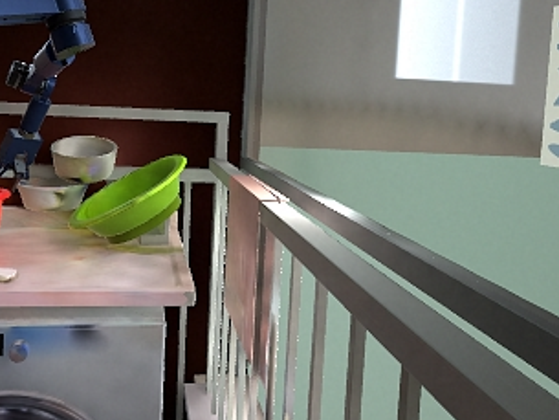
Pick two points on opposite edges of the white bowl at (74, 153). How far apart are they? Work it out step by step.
True size ≈ 18.2 cm
Edges: (53, 159), (115, 159)
Size in pixels = 115 - 53 = 62 px
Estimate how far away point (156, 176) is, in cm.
165.1
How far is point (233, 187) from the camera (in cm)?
131.7
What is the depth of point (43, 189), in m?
1.551
